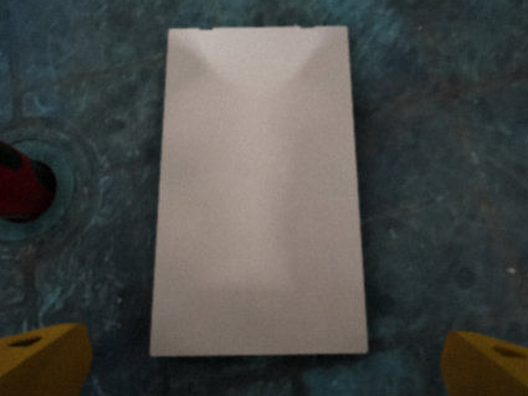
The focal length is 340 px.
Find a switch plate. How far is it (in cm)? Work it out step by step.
Pixel: (249, 201)
Endpoints: (254, 27), (259, 355)
Size in the image = √((259 − 254)² + (355 − 27)²) = 328 px
Real size ≈ 12.1 cm
Depth = focal length × real size ÷ size in the image = 340 × 12.1 ÷ 328 = 12.5 cm
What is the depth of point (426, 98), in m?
0.14
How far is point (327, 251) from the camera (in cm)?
11.7
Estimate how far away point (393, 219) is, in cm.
13.4
